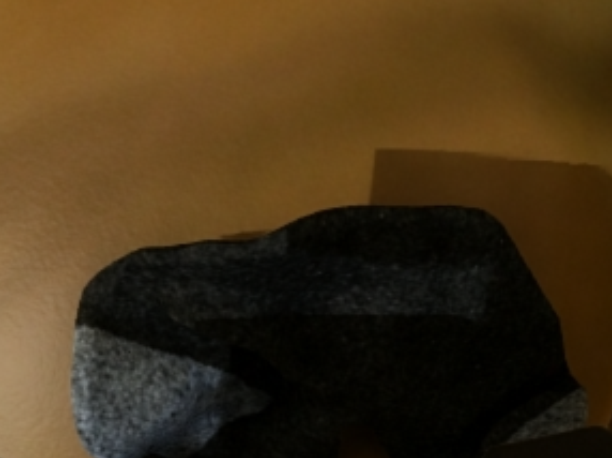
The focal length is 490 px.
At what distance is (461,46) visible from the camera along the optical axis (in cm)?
17.4

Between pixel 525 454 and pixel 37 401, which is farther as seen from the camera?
pixel 37 401

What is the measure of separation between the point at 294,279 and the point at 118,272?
41 millimetres

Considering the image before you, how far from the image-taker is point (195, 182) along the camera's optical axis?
15.0 cm

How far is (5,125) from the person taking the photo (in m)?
0.144

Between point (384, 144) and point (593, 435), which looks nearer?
point (593, 435)

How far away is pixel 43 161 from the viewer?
5.67 inches

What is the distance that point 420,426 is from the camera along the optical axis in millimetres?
138

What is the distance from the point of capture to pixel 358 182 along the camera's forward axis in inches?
6.25

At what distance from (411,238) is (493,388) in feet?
0.202

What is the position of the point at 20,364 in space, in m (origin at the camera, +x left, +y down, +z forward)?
(0.092, 0.044, 0.135)

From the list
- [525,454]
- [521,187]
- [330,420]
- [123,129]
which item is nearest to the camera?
[525,454]

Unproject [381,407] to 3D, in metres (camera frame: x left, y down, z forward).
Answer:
(-0.022, 0.049, 0.130)

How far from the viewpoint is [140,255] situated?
4.11 inches

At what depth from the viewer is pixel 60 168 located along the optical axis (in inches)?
5.69

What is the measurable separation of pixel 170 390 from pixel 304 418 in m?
0.037

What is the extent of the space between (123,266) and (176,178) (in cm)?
4.9
